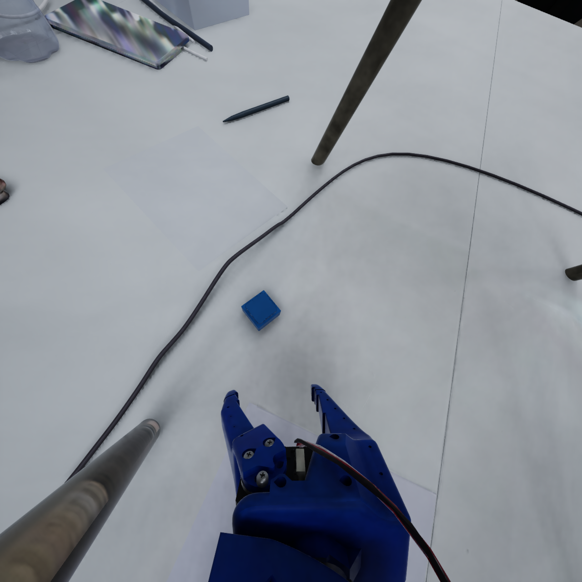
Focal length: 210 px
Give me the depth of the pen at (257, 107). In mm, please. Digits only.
364
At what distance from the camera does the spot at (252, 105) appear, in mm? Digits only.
376
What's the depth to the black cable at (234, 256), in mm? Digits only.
235
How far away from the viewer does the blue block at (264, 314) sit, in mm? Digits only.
227
